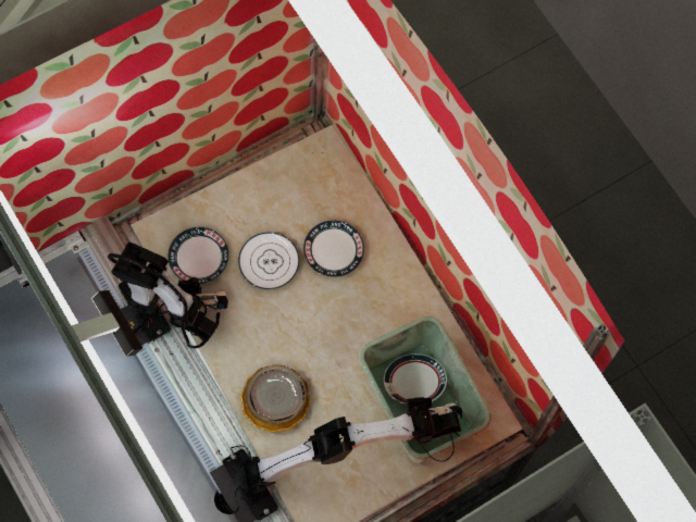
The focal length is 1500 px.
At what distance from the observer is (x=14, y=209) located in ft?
13.406

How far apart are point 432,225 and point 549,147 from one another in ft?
4.274

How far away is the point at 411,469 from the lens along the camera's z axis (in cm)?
422.0

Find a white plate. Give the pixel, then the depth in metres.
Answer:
[414, 375], 4.270 metres

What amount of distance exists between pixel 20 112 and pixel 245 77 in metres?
0.738

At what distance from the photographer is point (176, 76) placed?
391.8 cm

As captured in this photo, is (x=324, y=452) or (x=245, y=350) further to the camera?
(x=245, y=350)

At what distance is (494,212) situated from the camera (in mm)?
3747

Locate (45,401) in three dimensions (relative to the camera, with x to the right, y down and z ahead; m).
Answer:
(-0.860, 0.400, 4.251)

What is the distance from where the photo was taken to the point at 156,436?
4226mm

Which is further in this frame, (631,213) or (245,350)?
(631,213)

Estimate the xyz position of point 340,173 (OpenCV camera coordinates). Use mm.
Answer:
(-21, -265, 4523)

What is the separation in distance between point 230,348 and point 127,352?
3.187ft

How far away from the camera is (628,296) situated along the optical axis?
17.136ft

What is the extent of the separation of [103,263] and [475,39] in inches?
72.96

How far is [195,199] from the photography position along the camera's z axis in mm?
4480

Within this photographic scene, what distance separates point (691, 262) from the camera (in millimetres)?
5273

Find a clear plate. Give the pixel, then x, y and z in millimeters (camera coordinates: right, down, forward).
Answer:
[271, 393], at (-217, 375, 4244)

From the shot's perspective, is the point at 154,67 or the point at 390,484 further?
the point at 390,484
